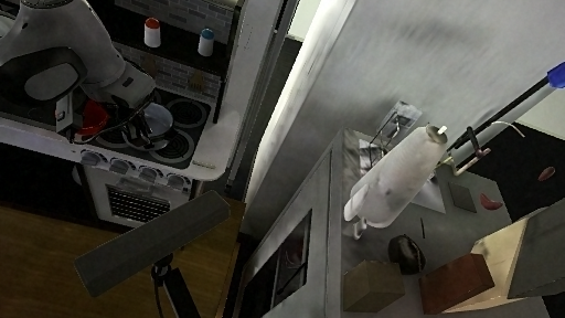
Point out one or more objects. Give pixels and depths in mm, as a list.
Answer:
- brown box [436,299]: 501 mm
- small carton [373,278]: 441 mm
- wooden utensil [194,82]: 886 mm

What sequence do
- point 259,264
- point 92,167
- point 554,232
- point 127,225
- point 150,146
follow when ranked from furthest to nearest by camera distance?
point 259,264 > point 127,225 > point 92,167 > point 150,146 > point 554,232

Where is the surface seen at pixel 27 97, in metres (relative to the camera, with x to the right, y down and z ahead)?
(-0.359, -0.086, 0.431)

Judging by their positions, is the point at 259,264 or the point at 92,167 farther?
the point at 259,264

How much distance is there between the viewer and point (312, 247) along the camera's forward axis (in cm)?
67.5

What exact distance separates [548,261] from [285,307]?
515mm

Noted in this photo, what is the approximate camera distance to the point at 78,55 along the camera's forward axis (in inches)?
18.22

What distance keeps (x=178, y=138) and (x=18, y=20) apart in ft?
1.44

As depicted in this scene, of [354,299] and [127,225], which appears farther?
[127,225]

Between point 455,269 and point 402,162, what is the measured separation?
18.6 centimetres

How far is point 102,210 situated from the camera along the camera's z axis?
1003 millimetres

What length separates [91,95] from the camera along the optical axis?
21.17 inches

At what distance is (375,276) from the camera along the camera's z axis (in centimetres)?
44.5

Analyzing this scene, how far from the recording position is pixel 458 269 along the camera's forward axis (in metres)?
0.48

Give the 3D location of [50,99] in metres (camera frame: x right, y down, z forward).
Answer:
(-0.343, -0.087, 0.454)

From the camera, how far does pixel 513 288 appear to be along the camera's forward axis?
1.460ft

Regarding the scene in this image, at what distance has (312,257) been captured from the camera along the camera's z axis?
65.6cm

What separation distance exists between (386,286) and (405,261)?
0.277 ft
